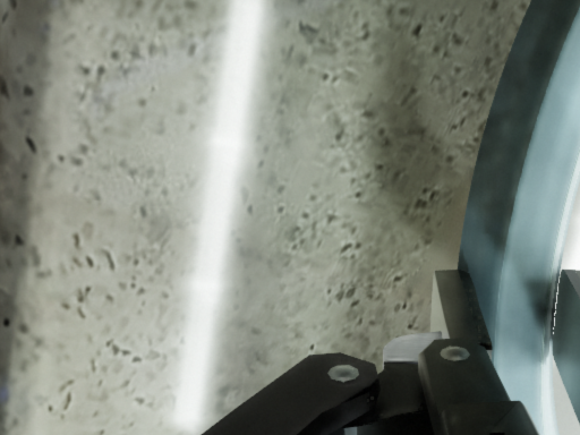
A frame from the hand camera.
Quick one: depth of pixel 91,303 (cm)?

21.7 cm.

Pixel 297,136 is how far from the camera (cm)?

24.8 cm.

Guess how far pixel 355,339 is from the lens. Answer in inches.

11.2 in.

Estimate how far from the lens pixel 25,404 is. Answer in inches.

8.5 in.

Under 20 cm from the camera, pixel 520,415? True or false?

True.

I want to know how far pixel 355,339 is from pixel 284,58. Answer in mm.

106 mm.

